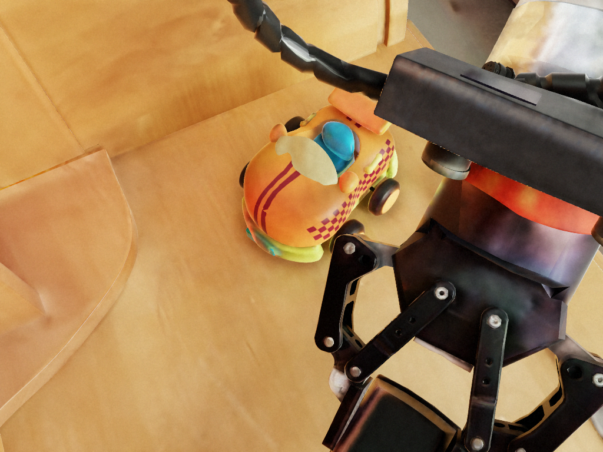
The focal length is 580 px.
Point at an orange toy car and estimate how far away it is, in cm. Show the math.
Location: (305, 186)
Edge pixels: (246, 225), (391, 134)
Size in the image = sqrt((391 - 246)**2 + (225 - 134)**2) = 171 px
Physical size ~ 11.7 cm
Depth = focal length * physical size / size in the image = 580 * 11.7 / 171 = 39.7 cm
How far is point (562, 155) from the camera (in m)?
0.17
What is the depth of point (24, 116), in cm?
38.6
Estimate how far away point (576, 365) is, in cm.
24.7
